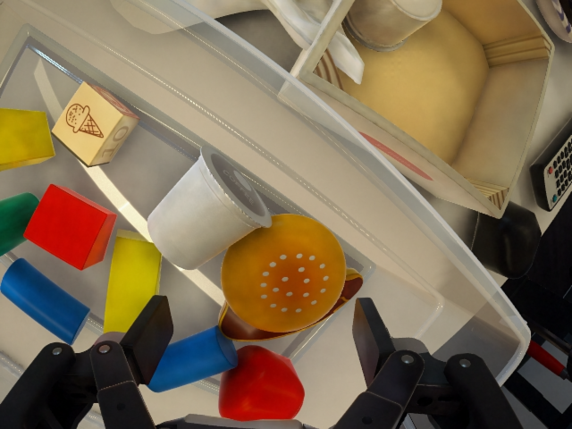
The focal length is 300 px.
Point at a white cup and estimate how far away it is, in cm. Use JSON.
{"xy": [209, 218], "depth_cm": 12.2}
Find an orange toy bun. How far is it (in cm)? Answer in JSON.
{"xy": [261, 278], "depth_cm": 14.6}
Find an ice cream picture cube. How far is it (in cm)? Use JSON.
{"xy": [91, 128], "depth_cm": 11.5}
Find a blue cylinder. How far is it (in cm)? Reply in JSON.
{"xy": [204, 345], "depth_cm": 15.8}
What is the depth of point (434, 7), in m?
0.114
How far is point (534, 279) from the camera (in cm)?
135.1
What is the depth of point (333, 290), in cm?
15.8
